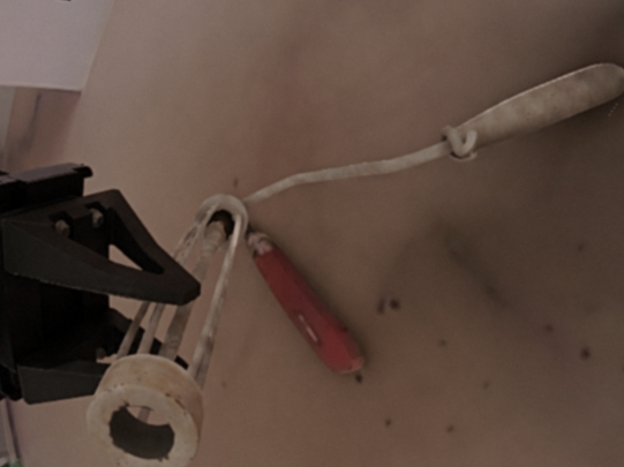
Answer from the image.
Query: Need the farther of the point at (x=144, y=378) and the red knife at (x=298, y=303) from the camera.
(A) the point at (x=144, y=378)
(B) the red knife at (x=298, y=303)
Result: (B)
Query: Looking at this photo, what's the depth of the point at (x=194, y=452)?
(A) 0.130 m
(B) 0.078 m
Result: (A)
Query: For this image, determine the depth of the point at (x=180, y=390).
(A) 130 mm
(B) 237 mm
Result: (A)
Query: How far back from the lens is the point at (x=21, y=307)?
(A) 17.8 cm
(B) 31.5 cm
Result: (A)
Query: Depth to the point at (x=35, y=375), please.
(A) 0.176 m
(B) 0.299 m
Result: (A)
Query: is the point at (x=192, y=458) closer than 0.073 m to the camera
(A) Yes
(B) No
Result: (B)
